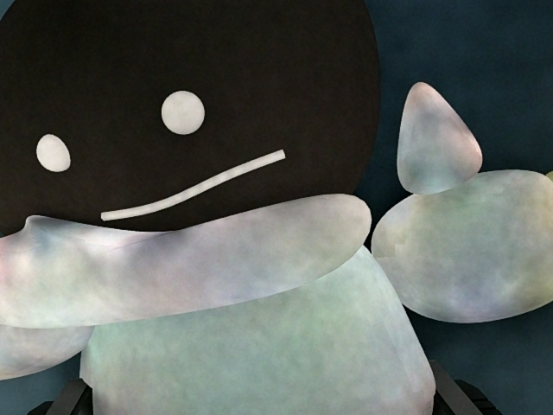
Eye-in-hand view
pixel 388,407 distance from lens	4 inches
front-most of pixel 192,39, pixel 155,332	pixel 192,39
estimated depth of pixel 64,331	5 inches
